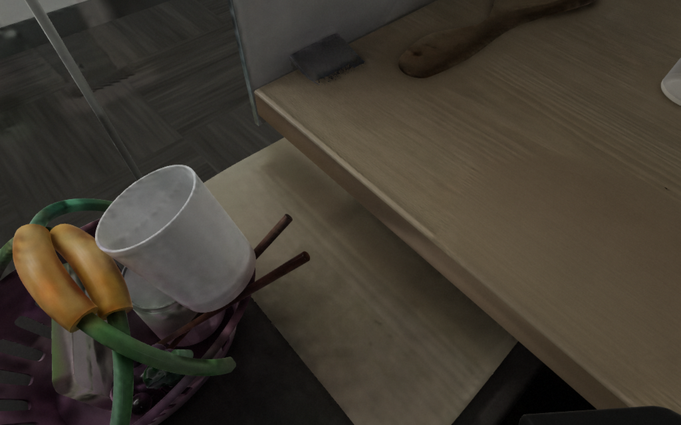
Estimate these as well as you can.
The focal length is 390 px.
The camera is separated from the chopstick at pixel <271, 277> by 26.5 centimeters.
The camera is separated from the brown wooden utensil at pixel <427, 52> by 38.2 centimeters.
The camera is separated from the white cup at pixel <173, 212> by 28.3 centimeters.
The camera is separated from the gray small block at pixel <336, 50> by 37.6 centimeters.
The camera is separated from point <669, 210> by 28.4 centimeters.
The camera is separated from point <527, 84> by 36.4 centimeters.
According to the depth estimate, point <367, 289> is 38.8 centimeters from the camera.
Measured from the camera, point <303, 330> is 36.3 centimeters away.
